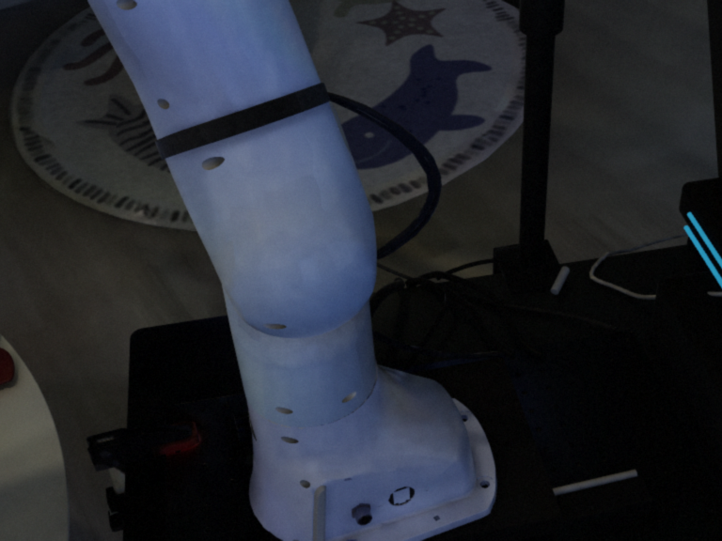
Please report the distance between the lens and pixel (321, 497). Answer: 0.84 m
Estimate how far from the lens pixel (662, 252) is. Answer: 1.23 m
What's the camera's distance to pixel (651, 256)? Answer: 1.23 m
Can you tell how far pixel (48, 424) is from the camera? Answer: 1.08 m
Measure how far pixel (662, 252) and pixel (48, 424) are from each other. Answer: 0.72 m
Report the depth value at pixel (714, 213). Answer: 1.06 m
